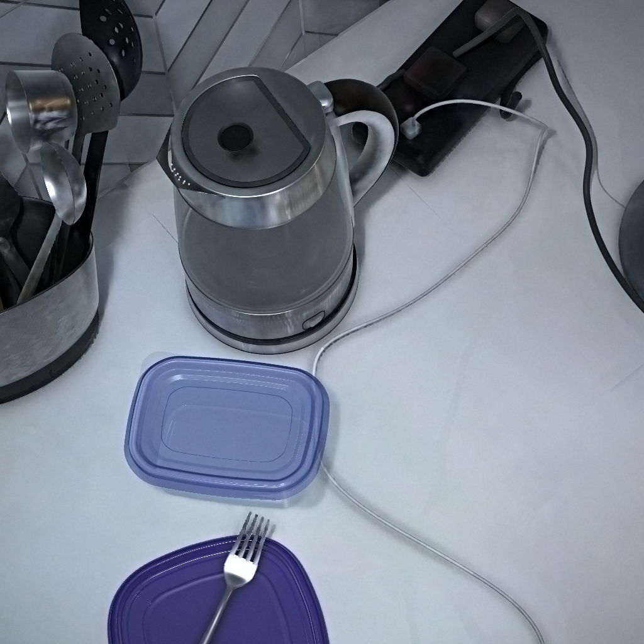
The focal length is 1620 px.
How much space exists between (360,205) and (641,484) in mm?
365

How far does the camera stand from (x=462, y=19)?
1.550m

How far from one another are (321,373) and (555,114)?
1.137 ft

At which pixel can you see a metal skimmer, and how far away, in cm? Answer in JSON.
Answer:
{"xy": [100, 120], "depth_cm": 127.9}

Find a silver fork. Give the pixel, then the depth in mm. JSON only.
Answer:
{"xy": [237, 575], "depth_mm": 1335}

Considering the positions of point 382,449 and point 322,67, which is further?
point 322,67

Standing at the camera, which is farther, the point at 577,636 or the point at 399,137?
the point at 399,137

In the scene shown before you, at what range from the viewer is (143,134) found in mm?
1489

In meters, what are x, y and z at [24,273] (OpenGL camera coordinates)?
(-0.252, 0.041, -1.374)

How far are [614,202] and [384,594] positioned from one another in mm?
427

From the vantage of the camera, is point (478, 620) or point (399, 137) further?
point (399, 137)

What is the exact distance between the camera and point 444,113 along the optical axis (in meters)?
1.502

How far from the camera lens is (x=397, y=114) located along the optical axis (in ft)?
4.934

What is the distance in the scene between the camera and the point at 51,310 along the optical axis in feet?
4.352

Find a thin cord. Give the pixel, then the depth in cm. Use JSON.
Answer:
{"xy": [517, 211], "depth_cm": 148.2}

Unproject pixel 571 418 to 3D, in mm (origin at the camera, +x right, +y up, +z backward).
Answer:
(214, -83, -1390)

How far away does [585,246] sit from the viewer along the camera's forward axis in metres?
1.466

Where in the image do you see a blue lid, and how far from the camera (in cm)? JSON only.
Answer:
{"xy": [227, 440], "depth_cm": 132.2}

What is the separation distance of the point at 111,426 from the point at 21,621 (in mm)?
185

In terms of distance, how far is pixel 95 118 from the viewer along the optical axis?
1283mm

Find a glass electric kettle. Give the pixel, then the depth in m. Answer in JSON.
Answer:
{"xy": [283, 131], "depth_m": 1.255}

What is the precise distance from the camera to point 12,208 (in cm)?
133.4

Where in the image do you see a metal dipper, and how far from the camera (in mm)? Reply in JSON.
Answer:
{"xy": [33, 106], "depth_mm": 1240}
